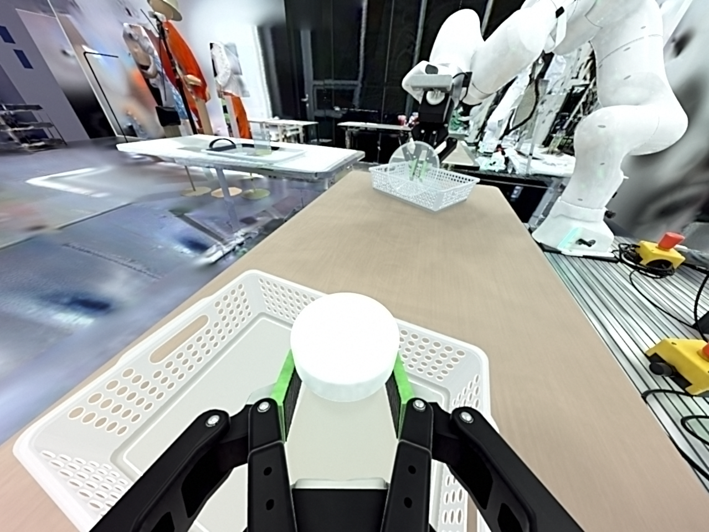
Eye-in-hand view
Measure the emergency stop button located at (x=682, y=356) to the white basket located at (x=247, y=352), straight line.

roughly 71.2 centimeters

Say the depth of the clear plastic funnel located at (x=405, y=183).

Looks like 49.0 centimeters.

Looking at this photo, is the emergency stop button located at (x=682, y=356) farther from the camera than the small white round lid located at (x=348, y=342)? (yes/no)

Yes.

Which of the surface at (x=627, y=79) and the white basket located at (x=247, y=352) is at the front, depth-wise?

Going with the white basket located at (x=247, y=352).

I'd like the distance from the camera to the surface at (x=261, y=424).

Somewhere near 9.0 centimeters.

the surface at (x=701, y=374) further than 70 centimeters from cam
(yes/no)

No.

